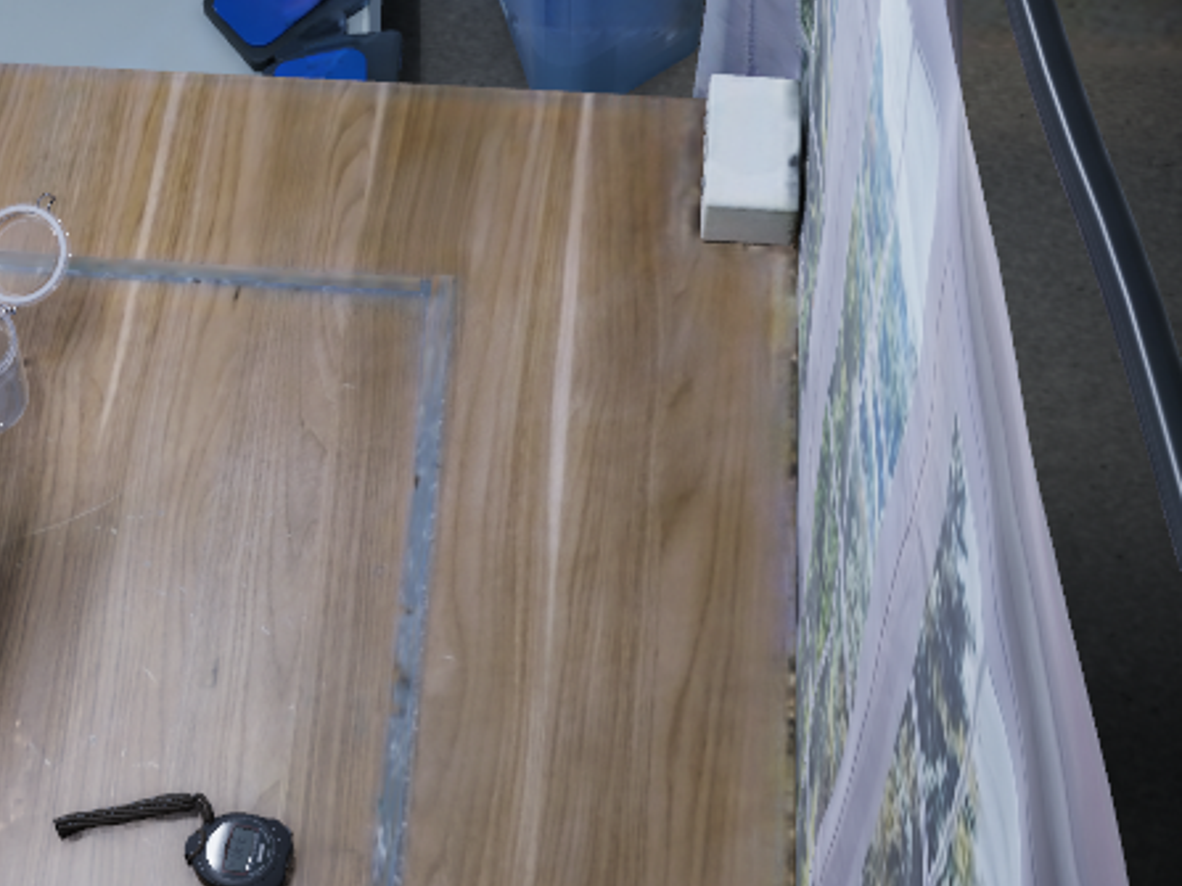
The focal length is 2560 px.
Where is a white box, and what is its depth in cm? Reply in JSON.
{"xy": [757, 154], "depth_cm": 201.0}
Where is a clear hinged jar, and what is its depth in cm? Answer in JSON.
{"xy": [19, 241], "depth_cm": 194.7}
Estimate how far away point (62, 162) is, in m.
2.105
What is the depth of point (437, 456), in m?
1.916
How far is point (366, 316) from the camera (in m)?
1.997
